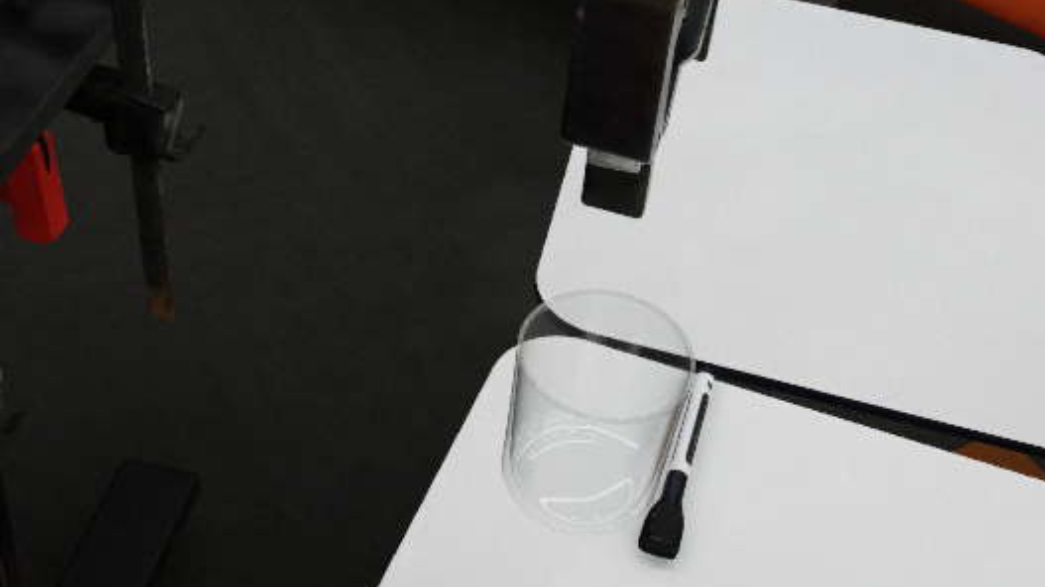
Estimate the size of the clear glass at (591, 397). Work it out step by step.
Actual span ~ 11.6 cm
Edges: (549, 529), (626, 293)
Span in the image = sqrt((626 - 549)**2 + (529 - 293)**2) = 248 px
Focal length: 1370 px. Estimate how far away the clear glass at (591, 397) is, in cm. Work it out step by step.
Depth = focal length * actual span / span in the image = 1370 * 11.6 / 248 = 64.1 cm
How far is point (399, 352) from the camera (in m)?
1.561
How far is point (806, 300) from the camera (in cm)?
80.3
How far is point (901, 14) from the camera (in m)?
2.349
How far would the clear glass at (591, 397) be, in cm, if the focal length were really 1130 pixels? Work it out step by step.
Depth = focal length * actual span / span in the image = 1130 * 11.6 / 248 = 52.9 cm
